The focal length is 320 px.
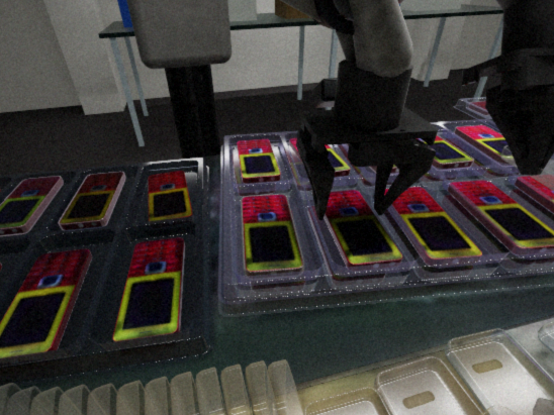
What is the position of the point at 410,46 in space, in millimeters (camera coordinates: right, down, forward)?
(94, -113, 234)

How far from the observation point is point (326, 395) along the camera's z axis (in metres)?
0.225

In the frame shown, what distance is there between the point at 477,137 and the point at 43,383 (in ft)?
1.989

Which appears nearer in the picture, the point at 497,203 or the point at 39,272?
the point at 39,272

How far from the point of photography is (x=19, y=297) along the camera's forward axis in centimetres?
27.7

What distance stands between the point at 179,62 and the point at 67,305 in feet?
1.568

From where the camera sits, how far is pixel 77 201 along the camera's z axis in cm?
40.3

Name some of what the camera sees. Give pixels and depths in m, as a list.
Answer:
- clear case (295,414): 0.165 m
- phone (38,300): 0.275 m

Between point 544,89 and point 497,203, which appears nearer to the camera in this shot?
point 544,89

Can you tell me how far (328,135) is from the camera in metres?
0.256

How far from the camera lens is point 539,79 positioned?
26.4cm

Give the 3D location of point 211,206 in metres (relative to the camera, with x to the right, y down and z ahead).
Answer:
(-0.086, -0.001, 0.419)

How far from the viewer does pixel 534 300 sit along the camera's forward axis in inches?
11.64

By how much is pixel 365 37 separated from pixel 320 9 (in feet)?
0.113

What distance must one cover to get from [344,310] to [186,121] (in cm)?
64.4

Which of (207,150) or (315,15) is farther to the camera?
(207,150)

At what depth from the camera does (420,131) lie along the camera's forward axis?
0.867ft

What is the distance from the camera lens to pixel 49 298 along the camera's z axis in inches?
10.89
